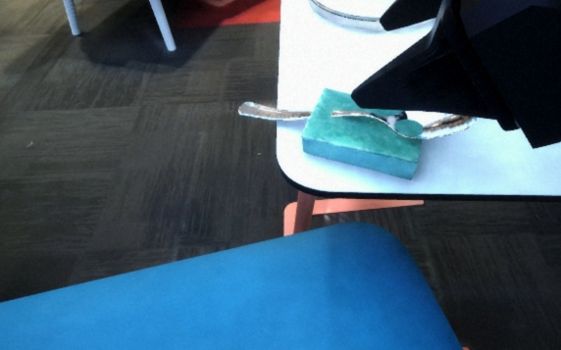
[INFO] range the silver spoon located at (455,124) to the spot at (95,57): 1.69 m
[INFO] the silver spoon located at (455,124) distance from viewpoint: 0.22 m
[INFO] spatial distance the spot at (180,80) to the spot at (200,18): 0.54 m
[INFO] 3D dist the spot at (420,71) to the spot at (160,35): 1.72 m
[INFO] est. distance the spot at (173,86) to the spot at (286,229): 0.82 m
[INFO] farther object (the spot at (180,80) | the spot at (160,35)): the spot at (160,35)
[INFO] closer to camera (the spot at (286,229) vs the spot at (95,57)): the spot at (286,229)
